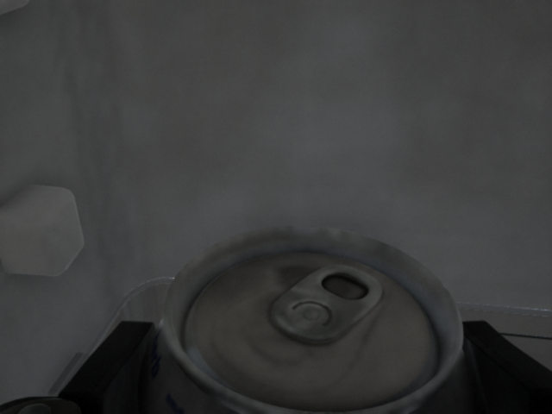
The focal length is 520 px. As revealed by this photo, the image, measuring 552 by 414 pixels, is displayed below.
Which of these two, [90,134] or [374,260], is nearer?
[374,260]

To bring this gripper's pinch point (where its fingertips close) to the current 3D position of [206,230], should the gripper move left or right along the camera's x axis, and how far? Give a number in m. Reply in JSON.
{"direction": "left", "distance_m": 0.029}

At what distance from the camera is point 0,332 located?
5.11 inches

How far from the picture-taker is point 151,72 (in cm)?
14.9

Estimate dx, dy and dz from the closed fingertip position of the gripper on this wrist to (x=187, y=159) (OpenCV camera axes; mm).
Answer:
(-34, -48, 39)

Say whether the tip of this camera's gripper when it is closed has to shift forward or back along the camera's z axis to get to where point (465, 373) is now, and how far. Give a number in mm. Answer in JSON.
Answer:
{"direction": "back", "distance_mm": 30}

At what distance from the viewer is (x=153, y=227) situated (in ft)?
0.581

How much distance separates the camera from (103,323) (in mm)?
181

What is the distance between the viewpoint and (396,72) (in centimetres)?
14.1

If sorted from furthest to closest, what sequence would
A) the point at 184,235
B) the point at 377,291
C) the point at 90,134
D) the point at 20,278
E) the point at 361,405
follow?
the point at 184,235 > the point at 90,134 > the point at 20,278 > the point at 377,291 > the point at 361,405

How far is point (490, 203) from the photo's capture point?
158 mm

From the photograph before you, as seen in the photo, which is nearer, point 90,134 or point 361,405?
point 361,405

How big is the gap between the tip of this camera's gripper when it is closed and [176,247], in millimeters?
73

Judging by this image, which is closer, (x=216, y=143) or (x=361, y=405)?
(x=361, y=405)

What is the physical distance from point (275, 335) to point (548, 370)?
0.046m

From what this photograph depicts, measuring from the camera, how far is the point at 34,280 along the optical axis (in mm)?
140

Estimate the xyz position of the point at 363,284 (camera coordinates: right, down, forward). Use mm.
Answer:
(18, 16, 108)

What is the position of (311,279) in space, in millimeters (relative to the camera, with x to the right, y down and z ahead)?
(7, 15, 107)

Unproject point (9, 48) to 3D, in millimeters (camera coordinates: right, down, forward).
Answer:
(-62, -37, 121)

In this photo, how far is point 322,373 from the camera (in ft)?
0.281

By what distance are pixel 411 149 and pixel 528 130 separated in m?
0.032

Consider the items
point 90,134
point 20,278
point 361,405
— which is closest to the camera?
point 361,405

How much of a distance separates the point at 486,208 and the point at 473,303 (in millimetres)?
38

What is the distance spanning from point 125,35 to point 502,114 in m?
0.107

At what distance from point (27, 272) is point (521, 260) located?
0.146m

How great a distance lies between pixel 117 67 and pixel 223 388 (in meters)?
0.105

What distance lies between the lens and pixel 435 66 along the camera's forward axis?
0.139 metres
